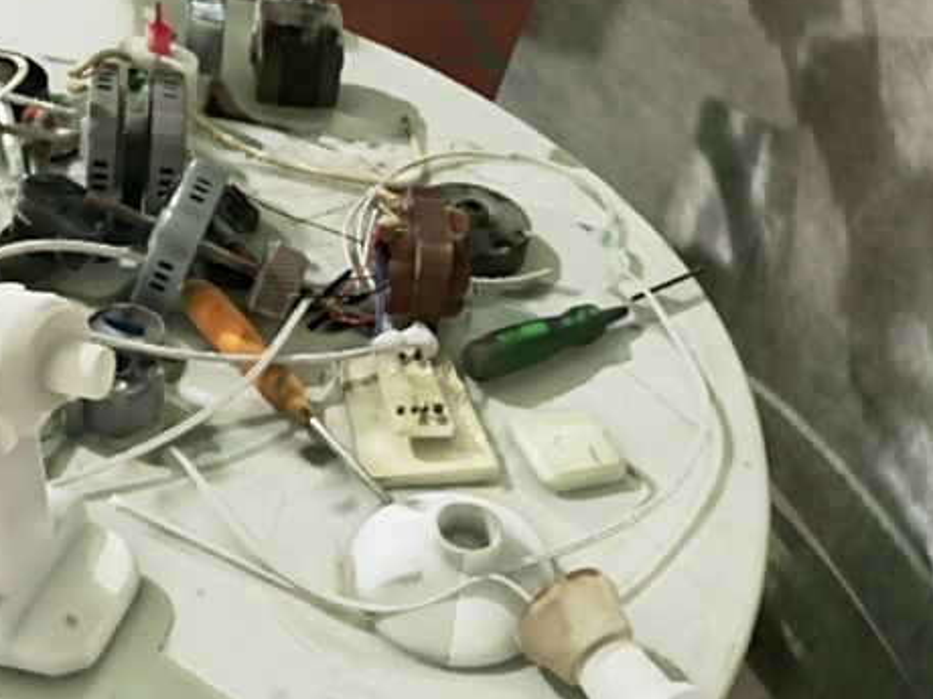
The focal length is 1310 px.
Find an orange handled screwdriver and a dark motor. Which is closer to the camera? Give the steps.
Orange handled screwdriver: at (211, 311), depth ~ 79.0 cm
Dark motor: at (301, 25), depth ~ 97.1 cm
Comparison: 79.0 < 97.1
Closer: orange handled screwdriver
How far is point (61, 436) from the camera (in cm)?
72.3
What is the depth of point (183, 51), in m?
0.941
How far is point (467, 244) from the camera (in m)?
0.816
